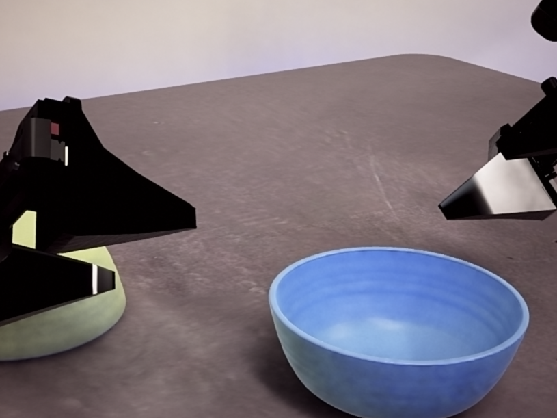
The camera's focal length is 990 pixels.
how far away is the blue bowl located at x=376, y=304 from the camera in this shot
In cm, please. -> 58.4
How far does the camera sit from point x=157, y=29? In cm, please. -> 110.8
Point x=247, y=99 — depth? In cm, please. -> 109.4
